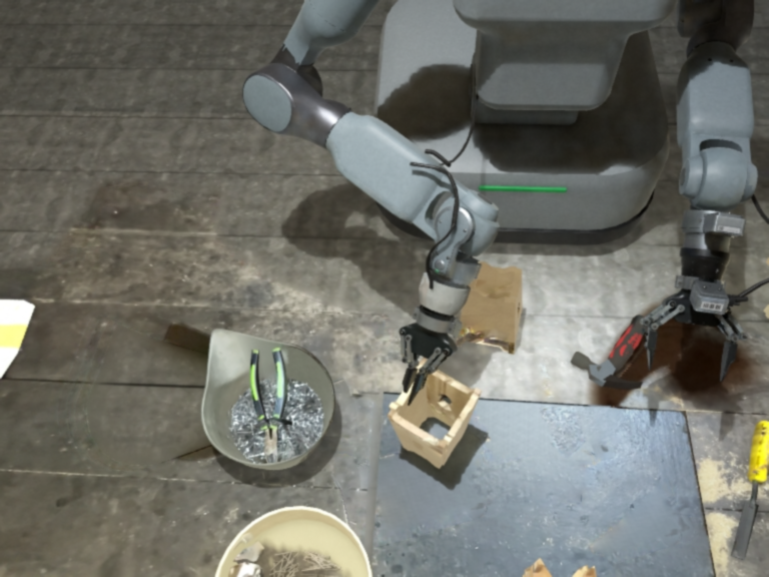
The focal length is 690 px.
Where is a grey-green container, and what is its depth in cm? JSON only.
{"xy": [220, 373], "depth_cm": 123.1}
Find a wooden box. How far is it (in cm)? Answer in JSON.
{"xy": [403, 416], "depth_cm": 110.9}
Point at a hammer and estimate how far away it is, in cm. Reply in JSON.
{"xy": [607, 377], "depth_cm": 126.7}
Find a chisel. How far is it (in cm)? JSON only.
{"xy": [759, 440], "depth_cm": 119.0}
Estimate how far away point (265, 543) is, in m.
1.14
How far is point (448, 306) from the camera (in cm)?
102.9
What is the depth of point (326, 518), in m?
1.11
